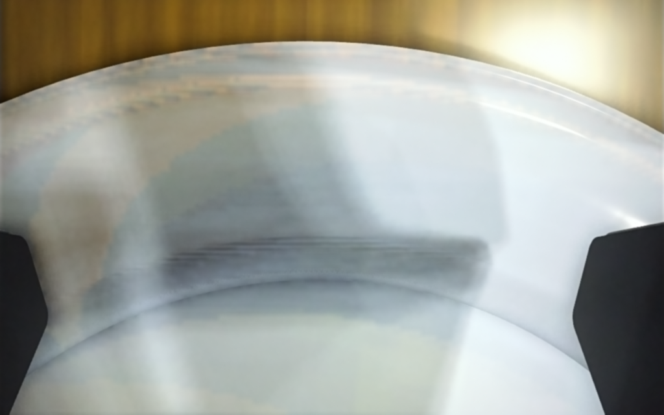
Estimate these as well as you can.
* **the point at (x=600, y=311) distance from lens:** 7.4 cm
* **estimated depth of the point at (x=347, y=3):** 10.3 cm
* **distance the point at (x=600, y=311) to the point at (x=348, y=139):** 3.7 cm
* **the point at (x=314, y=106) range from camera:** 9.3 cm
